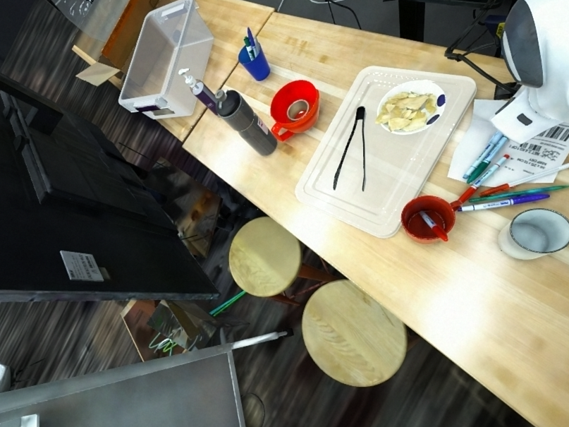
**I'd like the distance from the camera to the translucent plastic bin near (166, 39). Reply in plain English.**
The distance from the camera to the translucent plastic bin near (166, 39) is 1177 millimeters.

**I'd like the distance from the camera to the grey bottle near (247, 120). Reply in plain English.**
The distance from the camera to the grey bottle near (247, 120) is 706 millimeters.

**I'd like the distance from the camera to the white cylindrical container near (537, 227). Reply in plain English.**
The distance from the camera to the white cylindrical container near (537, 227) is 584 millimeters.

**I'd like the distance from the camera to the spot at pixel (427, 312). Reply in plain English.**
The distance from the camera to the spot at pixel (427, 312) is 612 millimeters.

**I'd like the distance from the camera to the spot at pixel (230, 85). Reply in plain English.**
The distance from the camera to the spot at pixel (230, 85) is 1021 millimeters.

